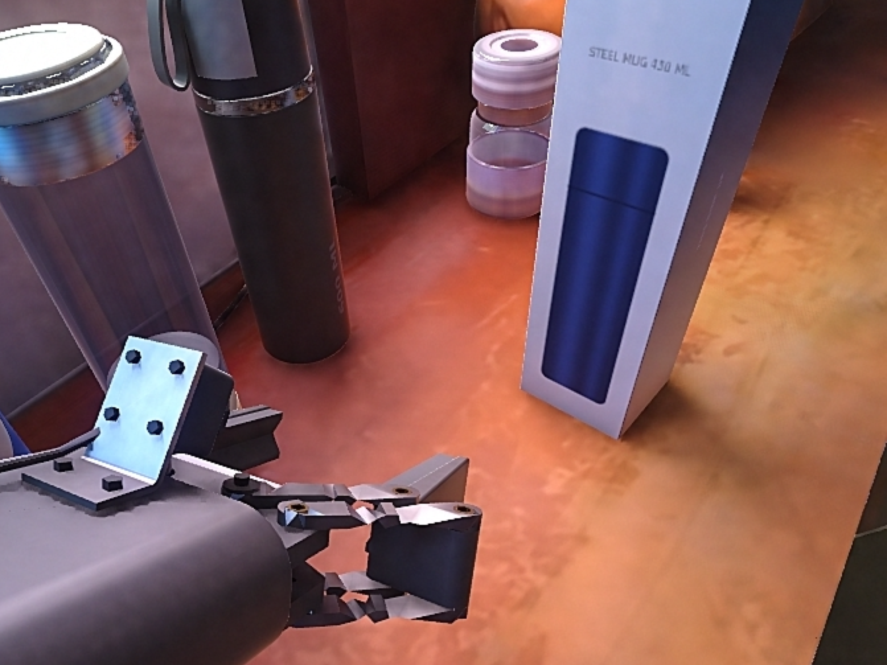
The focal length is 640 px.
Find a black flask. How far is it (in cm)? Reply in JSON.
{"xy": [274, 209], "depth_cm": 35.7}
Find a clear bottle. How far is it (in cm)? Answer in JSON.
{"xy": [99, 275], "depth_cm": 28.0}
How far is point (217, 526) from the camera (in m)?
0.147
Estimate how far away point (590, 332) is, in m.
0.345
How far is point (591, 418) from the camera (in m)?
0.384
